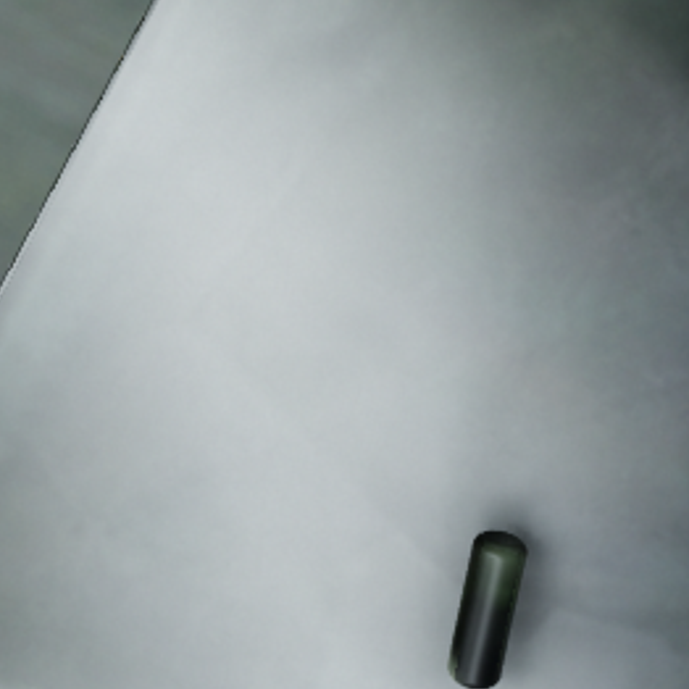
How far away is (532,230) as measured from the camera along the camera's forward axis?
206 mm

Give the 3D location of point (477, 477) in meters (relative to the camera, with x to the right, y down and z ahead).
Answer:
(0.022, 0.021, 0.216)

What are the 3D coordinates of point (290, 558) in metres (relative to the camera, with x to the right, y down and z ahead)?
(-0.008, 0.035, 0.223)

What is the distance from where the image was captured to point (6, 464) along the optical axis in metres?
0.225

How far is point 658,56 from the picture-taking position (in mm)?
198

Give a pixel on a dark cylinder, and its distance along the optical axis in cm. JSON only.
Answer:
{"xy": [477, 598], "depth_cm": 21.1}

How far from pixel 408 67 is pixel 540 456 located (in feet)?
0.215

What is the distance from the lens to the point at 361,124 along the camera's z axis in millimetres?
206

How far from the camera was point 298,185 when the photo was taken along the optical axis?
0.209 metres

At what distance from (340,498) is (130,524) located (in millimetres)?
35

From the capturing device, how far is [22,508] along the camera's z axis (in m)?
0.226

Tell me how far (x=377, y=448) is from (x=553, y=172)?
5.3 cm

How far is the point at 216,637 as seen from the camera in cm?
22.7

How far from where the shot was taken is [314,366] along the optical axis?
0.706 ft
